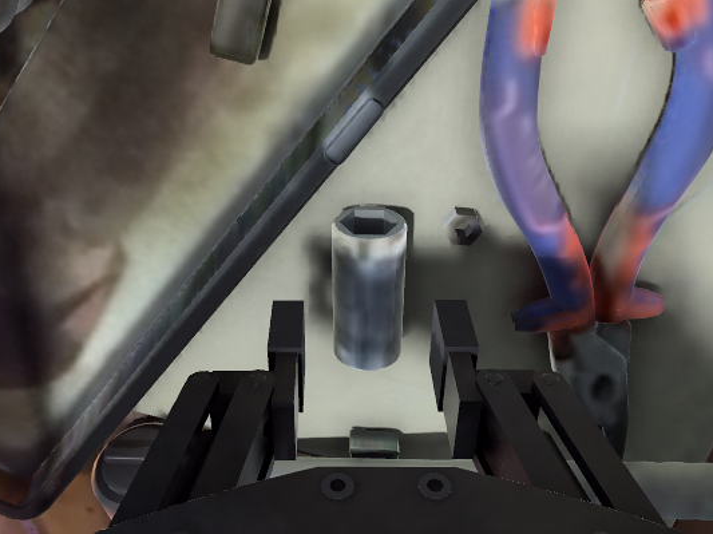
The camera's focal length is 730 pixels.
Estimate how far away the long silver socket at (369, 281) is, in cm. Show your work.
Actual size ≈ 4.8 cm
Edges: (369, 206), (369, 370)
Size in pixels = 370 - 206 = 164 px
Depth = focal length × actual size / size in pixels = 730 × 4.8 / 164 = 21.4 cm
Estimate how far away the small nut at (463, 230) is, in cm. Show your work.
Actual size ≈ 1.2 cm
Edges: (454, 207), (469, 246)
Size in pixels = √((469 - 454)² + (246 - 207)²) = 42 px
Depth = focal length × actual size / size in pixels = 730 × 1.2 / 42 = 20.9 cm
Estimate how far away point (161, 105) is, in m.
0.176
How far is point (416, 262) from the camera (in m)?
0.222
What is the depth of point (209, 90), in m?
0.174
